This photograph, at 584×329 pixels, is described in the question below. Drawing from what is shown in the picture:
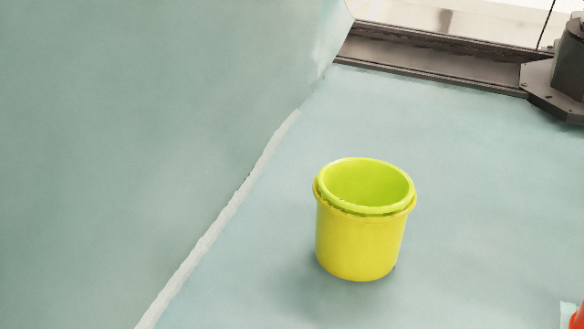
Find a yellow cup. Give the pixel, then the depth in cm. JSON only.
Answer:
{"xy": [355, 258], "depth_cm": 52.9}

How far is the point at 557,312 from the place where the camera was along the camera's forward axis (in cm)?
52.9

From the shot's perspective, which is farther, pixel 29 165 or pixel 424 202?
pixel 424 202

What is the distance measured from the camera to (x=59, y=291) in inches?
16.82

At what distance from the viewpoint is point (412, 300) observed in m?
0.53

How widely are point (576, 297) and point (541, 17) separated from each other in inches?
35.11

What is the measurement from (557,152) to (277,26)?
0.36m

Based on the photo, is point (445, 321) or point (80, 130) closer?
point (80, 130)

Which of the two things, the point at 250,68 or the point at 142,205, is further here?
the point at 250,68

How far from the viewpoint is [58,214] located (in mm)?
430

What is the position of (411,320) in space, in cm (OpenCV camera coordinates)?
(9.2, 12.0, 51.0)

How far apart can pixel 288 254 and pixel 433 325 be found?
0.444 feet

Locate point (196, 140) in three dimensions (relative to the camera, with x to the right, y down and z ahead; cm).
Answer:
(-8.9, -2.3, 61.8)

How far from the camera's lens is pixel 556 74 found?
854 mm

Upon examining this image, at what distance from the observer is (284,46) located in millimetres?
816

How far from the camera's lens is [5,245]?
384 mm

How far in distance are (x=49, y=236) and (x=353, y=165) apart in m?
0.26

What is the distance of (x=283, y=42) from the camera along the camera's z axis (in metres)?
0.81
